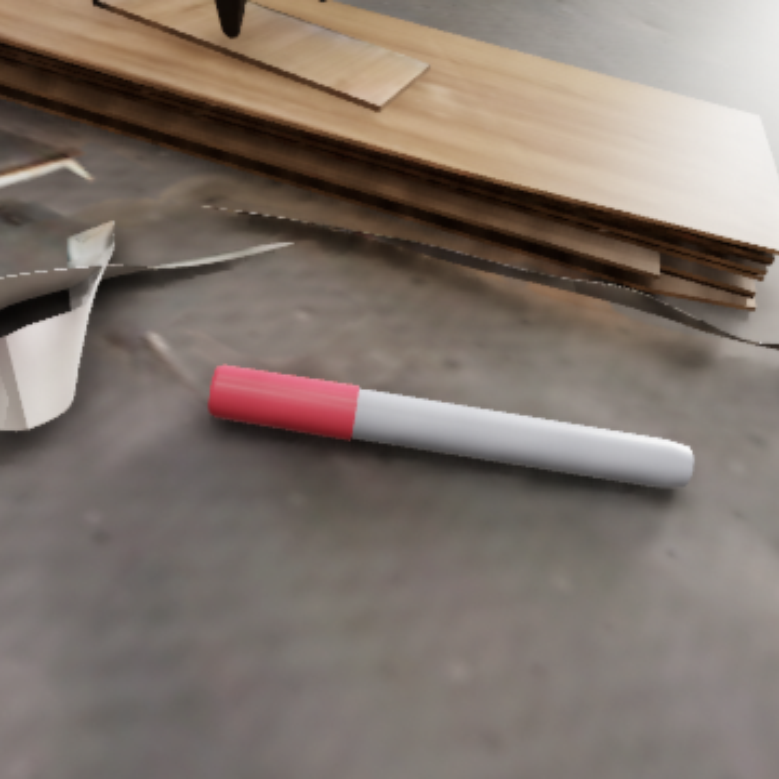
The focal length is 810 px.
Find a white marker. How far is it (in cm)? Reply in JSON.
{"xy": [552, 455], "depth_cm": 24.2}
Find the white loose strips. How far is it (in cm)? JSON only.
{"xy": [22, 373], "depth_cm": 21.4}
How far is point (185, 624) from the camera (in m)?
0.20
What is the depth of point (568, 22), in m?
0.60
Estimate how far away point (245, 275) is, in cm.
30.3
